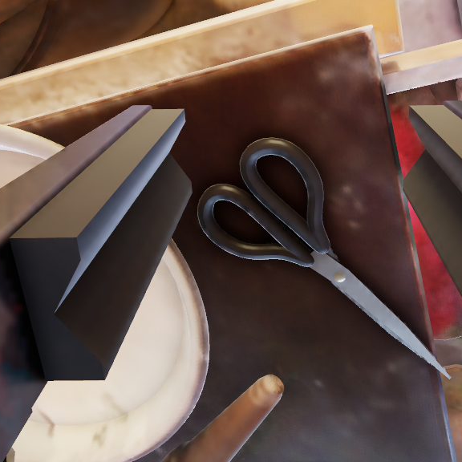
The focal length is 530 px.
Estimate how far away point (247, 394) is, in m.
0.326
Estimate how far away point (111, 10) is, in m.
0.607
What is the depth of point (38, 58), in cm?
47.8
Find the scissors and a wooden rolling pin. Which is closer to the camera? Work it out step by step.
Scissors: at (289, 242), depth ≈ 29.6 cm
Wooden rolling pin: at (228, 438), depth ≈ 33.1 cm
Comparison: 29.6 < 33.1
Answer: scissors
